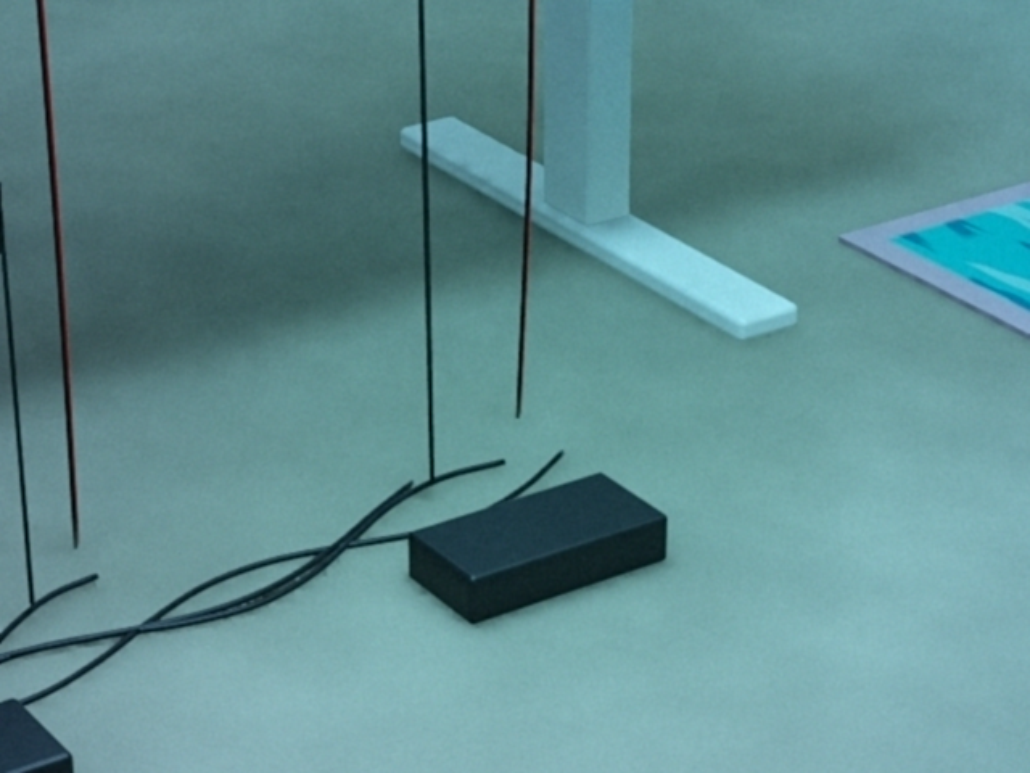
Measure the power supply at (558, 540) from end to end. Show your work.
Physical size ≈ 23.2 cm
Endpoints: (420, 585), (658, 509)
Apparent size = √((658 − 420)² + (585 − 509)²) = 250 px
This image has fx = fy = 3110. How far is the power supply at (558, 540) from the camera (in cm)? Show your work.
Depth = focal length × physical size / apparent size = 3110 × 23.2 / 250 = 288.6 cm
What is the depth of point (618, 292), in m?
3.44
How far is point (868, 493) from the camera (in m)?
3.01
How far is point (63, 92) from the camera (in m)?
4.01
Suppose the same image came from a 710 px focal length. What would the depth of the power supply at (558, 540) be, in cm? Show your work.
Depth = focal length × physical size / apparent size = 710 × 23.2 / 250 = 65.9 cm
